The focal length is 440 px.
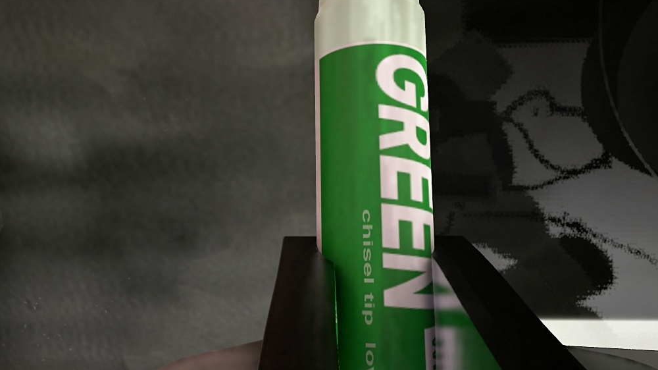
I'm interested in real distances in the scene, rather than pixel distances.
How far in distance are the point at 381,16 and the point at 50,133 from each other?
22.7cm

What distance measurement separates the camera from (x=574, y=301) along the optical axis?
7.93 inches

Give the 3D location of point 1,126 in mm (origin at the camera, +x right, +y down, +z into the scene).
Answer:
(-176, -32, 234)

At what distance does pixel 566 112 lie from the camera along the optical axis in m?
0.183

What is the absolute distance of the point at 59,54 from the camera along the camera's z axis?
21.8cm

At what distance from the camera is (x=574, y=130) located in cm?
18.4

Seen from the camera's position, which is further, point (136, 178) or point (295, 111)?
point (136, 178)

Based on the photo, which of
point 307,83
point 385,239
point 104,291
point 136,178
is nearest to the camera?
point 385,239

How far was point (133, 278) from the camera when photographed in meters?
0.244

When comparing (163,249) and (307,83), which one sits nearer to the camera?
(307,83)

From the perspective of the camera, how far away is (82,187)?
0.235m

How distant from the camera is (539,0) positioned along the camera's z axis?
17.5 cm

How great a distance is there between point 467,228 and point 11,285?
26.1 cm

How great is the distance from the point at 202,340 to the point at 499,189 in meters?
0.175

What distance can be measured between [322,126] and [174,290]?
0.206m

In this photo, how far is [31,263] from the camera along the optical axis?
253 millimetres

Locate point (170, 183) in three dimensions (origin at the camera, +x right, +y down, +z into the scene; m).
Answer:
(-0.082, -0.001, 0.226)

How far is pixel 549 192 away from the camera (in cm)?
19.2

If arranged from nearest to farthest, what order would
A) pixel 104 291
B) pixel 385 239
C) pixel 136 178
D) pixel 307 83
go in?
1. pixel 385 239
2. pixel 307 83
3. pixel 136 178
4. pixel 104 291

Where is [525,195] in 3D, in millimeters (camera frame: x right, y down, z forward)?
(84, 5, 194)

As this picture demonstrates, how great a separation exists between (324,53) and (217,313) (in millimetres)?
205

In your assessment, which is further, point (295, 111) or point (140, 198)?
point (140, 198)

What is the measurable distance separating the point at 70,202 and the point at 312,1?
167mm
